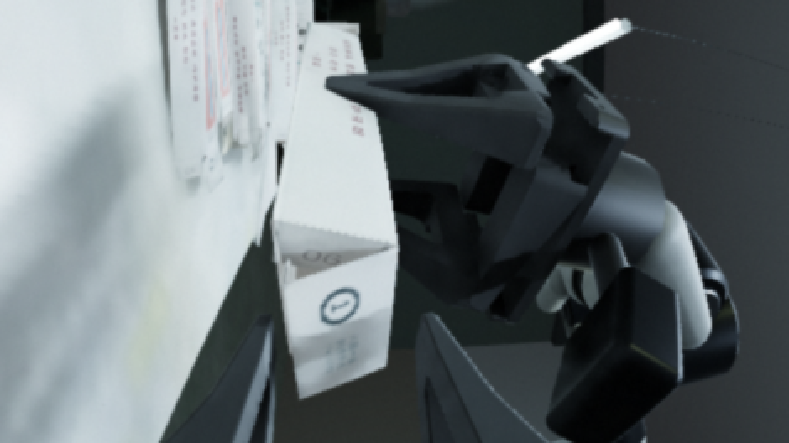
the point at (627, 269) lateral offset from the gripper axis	3in to the right
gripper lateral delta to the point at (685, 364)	8in to the right
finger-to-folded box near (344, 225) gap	1in
